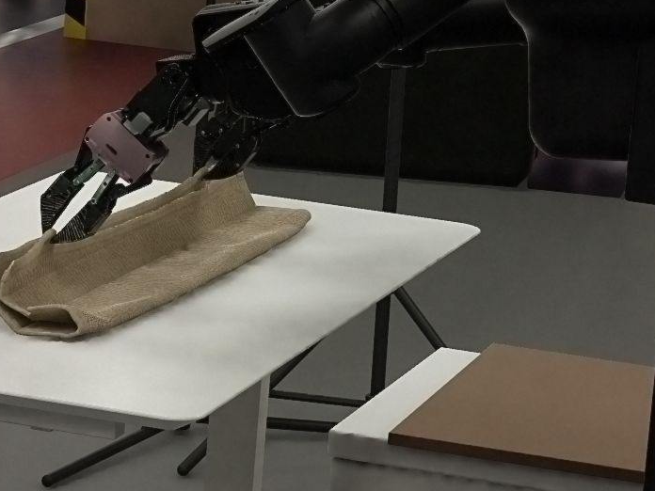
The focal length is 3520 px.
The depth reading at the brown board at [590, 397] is five hundred twenty-two centimetres.
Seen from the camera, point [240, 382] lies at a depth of three hundred seventy-nine centimetres.
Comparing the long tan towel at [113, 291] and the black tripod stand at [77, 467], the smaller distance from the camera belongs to the long tan towel.
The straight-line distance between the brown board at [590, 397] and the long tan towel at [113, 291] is one hundred twenty-eight centimetres.
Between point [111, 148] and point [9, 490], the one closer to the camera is point [111, 148].
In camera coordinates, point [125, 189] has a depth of three hundred ninety-eight centimetres.
